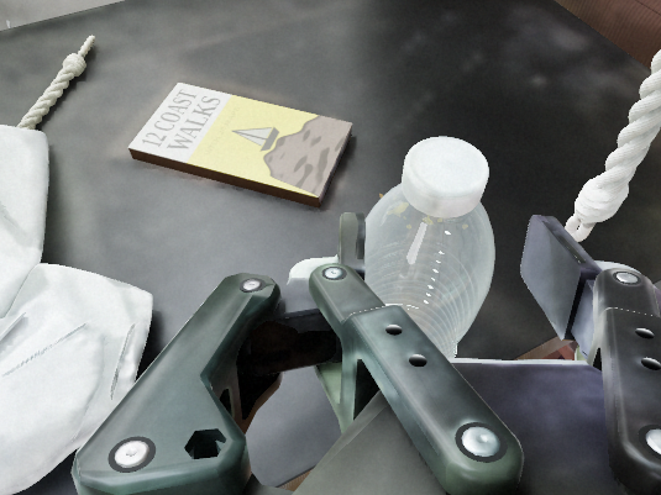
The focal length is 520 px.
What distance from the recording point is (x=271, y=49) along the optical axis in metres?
0.55

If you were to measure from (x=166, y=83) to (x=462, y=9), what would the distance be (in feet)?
1.12

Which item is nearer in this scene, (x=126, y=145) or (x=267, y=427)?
(x=267, y=427)

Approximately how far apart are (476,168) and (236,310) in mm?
108

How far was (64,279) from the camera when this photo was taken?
0.35 meters

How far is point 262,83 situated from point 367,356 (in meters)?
0.47

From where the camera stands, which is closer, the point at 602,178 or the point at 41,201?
the point at 602,178

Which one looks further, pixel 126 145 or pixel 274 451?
pixel 126 145

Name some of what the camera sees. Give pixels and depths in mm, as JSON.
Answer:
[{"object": "book", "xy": [250, 142], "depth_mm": 450}]

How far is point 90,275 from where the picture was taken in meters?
0.35

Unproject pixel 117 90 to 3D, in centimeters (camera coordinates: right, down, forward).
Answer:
(-20.7, -15.3, 51.1)

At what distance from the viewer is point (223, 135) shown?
0.46 meters

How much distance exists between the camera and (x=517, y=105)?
0.50 meters

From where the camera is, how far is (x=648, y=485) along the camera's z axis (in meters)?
0.07

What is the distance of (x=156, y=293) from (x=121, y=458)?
324 mm

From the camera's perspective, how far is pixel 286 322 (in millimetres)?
116

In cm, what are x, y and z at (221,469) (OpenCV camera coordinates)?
(-1.5, 3.1, 7.3)

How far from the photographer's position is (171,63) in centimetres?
53.5
